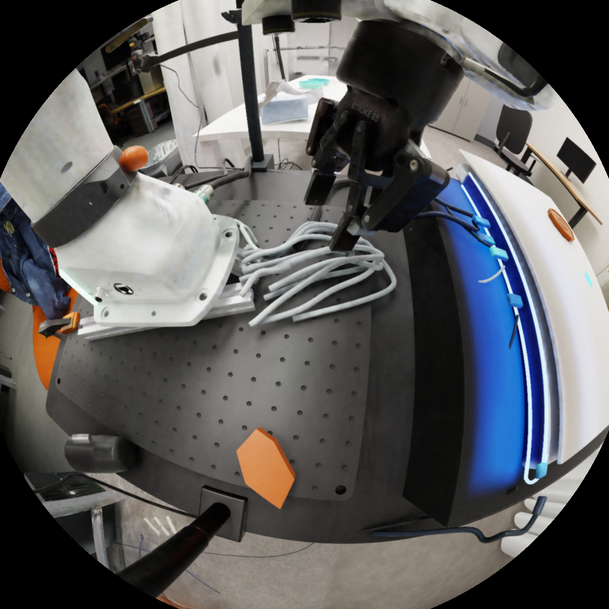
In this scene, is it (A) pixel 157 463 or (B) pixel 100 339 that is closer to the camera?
(A) pixel 157 463

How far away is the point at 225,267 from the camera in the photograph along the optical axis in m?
0.214

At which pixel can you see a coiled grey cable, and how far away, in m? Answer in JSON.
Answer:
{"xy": [299, 279], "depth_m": 0.254}

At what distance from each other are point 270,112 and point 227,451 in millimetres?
799

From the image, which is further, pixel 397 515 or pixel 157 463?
pixel 157 463

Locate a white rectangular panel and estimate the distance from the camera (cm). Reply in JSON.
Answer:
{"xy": [556, 345], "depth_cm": 9.7}

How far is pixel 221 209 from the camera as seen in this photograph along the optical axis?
33.0 cm

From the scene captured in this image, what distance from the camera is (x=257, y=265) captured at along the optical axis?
0.237 metres

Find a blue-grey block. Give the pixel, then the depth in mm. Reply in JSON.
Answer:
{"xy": [269, 109], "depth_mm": 501}

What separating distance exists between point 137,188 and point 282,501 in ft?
1.011

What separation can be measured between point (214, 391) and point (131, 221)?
17.9 cm

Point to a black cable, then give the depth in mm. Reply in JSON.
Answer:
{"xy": [237, 174], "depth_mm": 290}

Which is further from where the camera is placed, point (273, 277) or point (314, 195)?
point (273, 277)

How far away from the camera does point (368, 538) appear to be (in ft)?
0.472

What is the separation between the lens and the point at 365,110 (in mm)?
108

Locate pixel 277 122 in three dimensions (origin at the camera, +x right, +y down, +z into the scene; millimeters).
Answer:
(-87, -578, 556)

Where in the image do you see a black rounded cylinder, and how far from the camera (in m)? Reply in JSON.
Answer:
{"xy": [103, 455], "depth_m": 0.136}

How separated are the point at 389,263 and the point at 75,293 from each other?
3.042 ft

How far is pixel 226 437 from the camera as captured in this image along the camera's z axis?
18.9 centimetres

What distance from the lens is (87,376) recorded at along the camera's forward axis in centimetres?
20.3

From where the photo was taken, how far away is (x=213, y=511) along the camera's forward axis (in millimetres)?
135

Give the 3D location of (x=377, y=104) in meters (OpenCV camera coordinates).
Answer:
(0.045, -0.124, 0.098)
